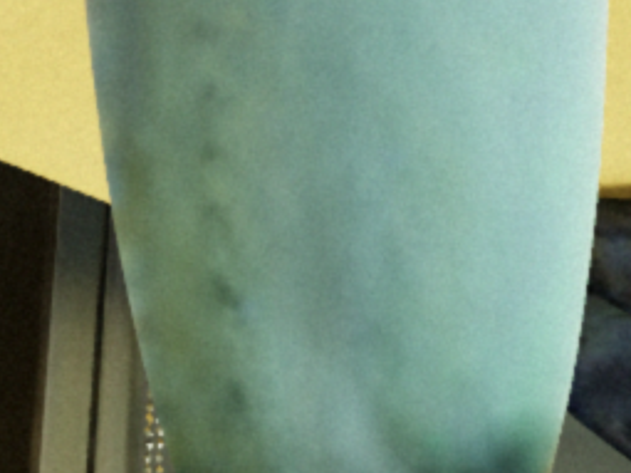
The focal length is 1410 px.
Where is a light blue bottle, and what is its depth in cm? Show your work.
Location: (424, 73)
Edges: (118, 252), (591, 252)
Apparent size = 591 − 118 = 473 px
Physical size ≈ 5.3 cm
Distance from the camera = focal length × physical size / apparent size = 1410 × 5.3 / 473 = 15.8 cm
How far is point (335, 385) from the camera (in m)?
0.144
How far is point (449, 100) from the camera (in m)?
0.144
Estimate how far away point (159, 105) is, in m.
0.155
